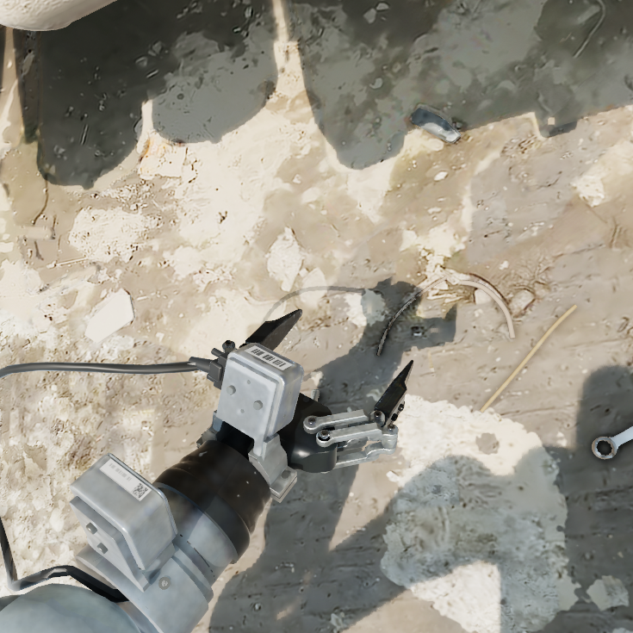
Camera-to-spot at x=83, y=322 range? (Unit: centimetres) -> 102.7
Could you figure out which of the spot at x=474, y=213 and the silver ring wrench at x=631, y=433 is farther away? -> spot at x=474, y=213
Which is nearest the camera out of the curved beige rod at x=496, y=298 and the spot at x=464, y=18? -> curved beige rod at x=496, y=298
